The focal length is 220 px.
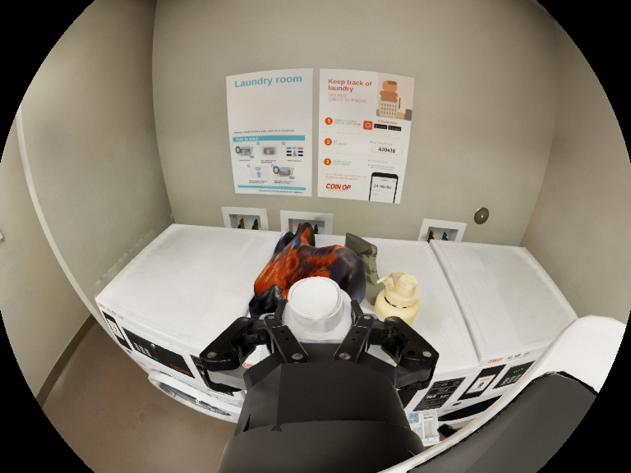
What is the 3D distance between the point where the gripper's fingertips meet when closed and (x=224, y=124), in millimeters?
1044

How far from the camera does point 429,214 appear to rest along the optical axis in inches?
40.99

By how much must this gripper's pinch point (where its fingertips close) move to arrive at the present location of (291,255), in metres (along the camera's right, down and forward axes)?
(-0.069, -0.015, 0.405)

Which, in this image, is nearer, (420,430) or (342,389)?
(342,389)

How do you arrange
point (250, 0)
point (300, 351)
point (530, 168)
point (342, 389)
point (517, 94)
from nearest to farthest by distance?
point (342, 389) → point (300, 351) → point (250, 0) → point (517, 94) → point (530, 168)

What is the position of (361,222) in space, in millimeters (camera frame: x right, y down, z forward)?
(237, -69, 1120)

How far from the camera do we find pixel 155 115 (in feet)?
2.981

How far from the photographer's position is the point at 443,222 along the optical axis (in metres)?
1.044

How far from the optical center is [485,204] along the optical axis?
95.3 centimetres

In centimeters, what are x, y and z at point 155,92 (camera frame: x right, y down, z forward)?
(-89.3, -80.6, 83.4)

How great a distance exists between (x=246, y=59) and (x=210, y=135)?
1.378 ft

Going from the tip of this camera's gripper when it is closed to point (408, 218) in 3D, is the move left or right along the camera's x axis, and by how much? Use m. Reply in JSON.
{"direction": "right", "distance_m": 0.474}

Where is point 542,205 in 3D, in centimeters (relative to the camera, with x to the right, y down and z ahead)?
(133.3, -18.1, 81.3)

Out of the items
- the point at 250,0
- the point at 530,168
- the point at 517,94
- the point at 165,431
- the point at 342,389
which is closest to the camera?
the point at 342,389

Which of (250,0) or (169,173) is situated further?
(169,173)

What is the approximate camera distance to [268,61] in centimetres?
75.6

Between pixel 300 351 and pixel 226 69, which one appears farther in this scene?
pixel 226 69

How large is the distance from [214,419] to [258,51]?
2.175m

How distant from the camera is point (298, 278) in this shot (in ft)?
1.852

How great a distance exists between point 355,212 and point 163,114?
119.9cm

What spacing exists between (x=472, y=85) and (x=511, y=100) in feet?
0.832

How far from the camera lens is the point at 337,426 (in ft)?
0.145

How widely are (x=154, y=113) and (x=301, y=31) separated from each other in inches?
35.72

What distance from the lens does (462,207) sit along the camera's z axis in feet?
3.240

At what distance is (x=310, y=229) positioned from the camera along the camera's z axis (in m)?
0.778

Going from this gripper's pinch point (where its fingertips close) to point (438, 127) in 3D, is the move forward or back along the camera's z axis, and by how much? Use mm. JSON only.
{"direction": "forward", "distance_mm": 605}

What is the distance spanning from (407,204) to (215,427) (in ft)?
6.100
